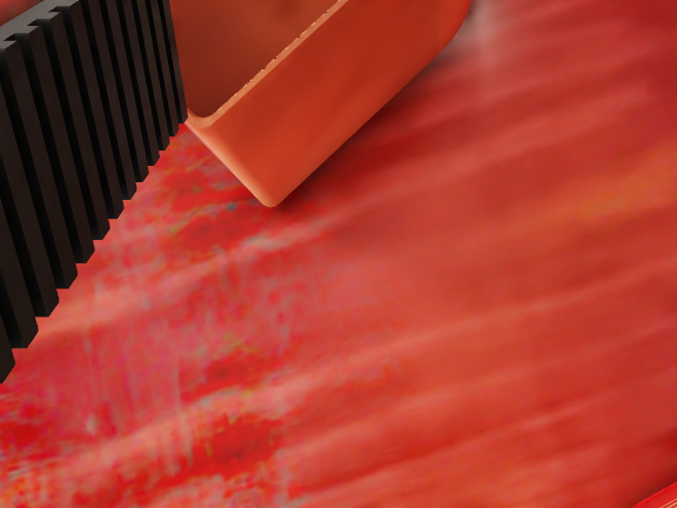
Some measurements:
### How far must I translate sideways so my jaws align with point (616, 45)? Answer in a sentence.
To line the gripper up with point (616, 45), it needs to move 48 mm right.

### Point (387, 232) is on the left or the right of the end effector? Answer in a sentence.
To grasp point (387, 232), the jaws have to slide left.

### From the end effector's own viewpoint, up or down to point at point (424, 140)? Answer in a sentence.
To point straight at point (424, 140), the robot's hand shifts in its camera picture down.

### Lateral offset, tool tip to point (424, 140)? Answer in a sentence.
I need to move sideways to line up with point (424, 140), and the move is 4 mm left.

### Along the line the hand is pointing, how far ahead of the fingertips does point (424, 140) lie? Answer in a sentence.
In the pointing direction, the distance still to close between the jaws and point (424, 140) is 103 mm.

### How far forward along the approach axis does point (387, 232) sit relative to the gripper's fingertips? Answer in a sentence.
In the gripper's forward direction, the gap from the tips to point (387, 232) measures 87 mm.

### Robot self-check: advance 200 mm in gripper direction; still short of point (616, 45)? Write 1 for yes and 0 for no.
0

